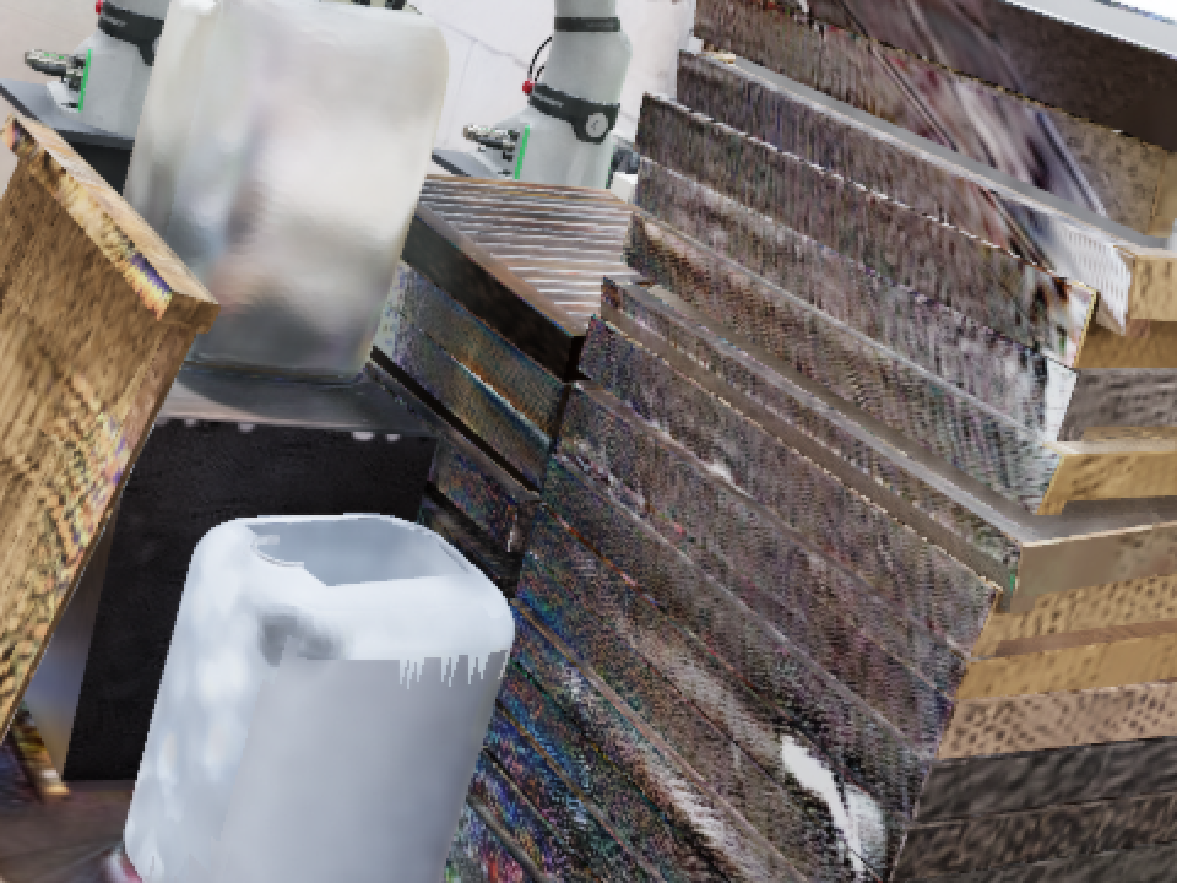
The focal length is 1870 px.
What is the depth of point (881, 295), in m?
1.435
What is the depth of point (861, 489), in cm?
144.1
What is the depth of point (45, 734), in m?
1.958
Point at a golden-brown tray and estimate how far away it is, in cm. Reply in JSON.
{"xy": [67, 388], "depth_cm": 181.2}
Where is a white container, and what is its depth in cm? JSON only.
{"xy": [383, 707], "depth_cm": 165.5}
